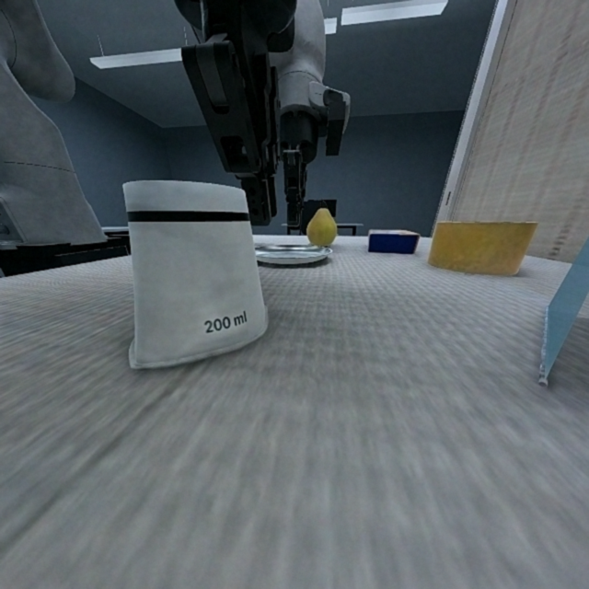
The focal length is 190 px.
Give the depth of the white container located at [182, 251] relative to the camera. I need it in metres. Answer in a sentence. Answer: The camera's distance to the white container located at [182, 251] comes out to 0.08 m.
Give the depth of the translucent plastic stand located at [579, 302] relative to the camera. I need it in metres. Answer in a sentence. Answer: The camera's distance to the translucent plastic stand located at [579, 302] comes out to 0.07 m.
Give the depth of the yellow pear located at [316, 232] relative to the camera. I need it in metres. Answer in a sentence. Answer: The camera's distance to the yellow pear located at [316, 232] comes out to 0.44 m.
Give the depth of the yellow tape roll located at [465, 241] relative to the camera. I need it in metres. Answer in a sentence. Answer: The camera's distance to the yellow tape roll located at [465, 241] comes out to 0.22 m.
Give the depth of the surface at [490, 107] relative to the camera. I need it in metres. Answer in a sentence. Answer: The camera's distance to the surface at [490, 107] comes out to 0.50 m.
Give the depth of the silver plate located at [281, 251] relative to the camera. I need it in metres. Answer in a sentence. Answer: The camera's distance to the silver plate located at [281, 251] comes out to 0.36 m.
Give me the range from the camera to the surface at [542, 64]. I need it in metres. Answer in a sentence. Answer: The photo places the surface at [542, 64] at a depth of 0.39 m.
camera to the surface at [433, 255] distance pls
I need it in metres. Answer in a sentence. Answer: From the lens, the surface at [433, 255] is about 0.26 m away.
